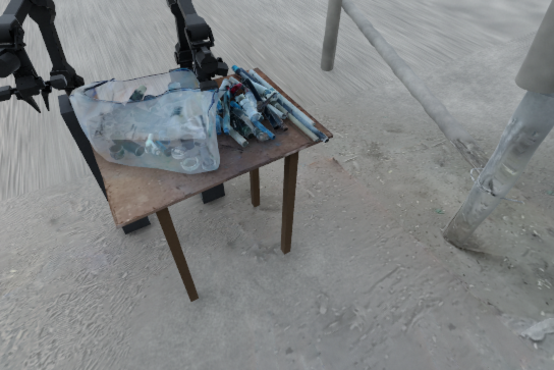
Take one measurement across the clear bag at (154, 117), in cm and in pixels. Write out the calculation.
Physical span ≈ 45.6 cm
Opposite edges: (74, 111), (215, 123)
Span in pixels = √((215 - 74)² + (123 - 111)²) = 142 px
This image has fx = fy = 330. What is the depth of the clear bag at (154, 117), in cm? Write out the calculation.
Distance = focal length · physical span / span in pixels = 330 · 45.6 / 142 = 106.0 cm
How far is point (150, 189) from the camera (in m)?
1.032
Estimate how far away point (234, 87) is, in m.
1.355
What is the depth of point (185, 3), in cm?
110.8
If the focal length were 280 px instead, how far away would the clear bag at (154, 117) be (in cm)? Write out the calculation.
Distance = focal length · physical span / span in pixels = 280 · 45.6 / 142 = 89.9 cm
